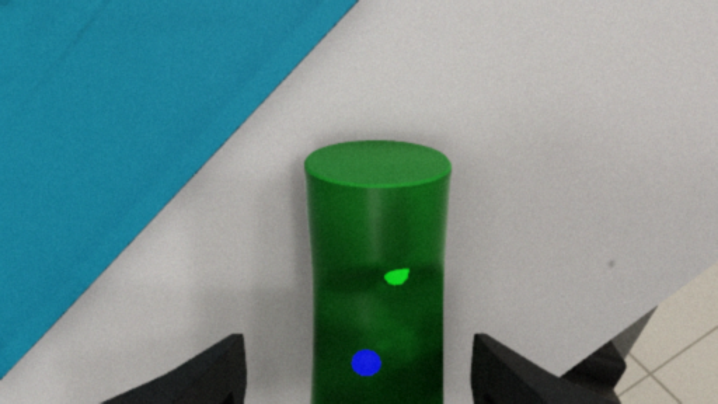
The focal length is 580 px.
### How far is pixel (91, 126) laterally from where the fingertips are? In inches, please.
Left by 2.6 in.

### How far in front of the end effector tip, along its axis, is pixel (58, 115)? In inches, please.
Approx. 0.9 in.

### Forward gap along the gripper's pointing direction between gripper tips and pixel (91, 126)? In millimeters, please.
Approx. 23 mm.

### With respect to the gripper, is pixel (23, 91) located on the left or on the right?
Left.

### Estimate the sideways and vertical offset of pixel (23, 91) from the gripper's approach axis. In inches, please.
Left by 3.2 in; up by 2.4 in.

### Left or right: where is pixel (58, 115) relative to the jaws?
Left.

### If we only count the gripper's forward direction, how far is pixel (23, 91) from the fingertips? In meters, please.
Approx. 0.024 m.

